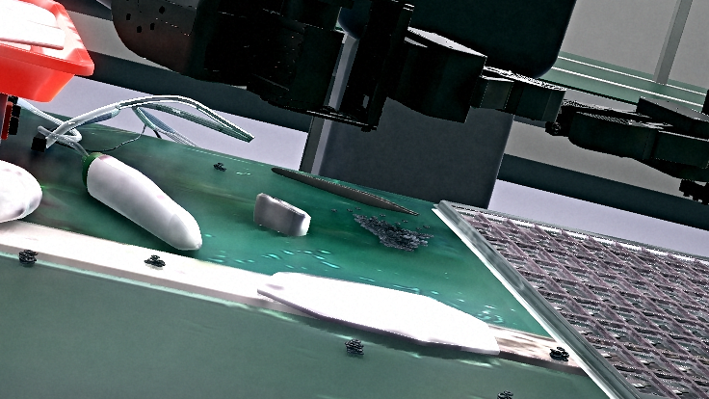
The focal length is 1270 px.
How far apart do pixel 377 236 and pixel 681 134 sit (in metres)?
0.29

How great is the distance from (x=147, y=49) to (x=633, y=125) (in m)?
0.40

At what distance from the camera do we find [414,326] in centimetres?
75.5

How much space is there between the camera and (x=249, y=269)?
0.81 metres

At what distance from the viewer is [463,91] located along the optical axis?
945 millimetres

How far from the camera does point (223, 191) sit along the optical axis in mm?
996

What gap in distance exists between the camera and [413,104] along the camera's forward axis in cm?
94.3

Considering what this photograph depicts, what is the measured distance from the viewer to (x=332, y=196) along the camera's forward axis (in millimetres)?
1083

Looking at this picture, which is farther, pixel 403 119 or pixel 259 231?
pixel 403 119

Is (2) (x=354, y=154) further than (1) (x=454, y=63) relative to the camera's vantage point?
Yes

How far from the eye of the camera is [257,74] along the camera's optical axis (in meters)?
0.91

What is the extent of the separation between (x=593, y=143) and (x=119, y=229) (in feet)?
1.35

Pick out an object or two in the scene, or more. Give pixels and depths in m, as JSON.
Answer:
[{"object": "dark grey tweezers", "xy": [360, 198], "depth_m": 1.081}, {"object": "thin curved tube", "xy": [146, 102], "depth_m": 0.972}, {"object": "white rounded cylinder", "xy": [102, 179], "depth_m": 0.857}]

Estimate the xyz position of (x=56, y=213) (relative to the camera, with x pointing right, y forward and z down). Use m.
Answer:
(-0.193, 0.817, 0.009)

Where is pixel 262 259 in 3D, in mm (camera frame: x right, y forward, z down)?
(-61, 837, 40)

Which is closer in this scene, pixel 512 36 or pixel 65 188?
pixel 65 188

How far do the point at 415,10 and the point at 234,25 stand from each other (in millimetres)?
362

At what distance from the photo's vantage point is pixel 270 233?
90.7cm
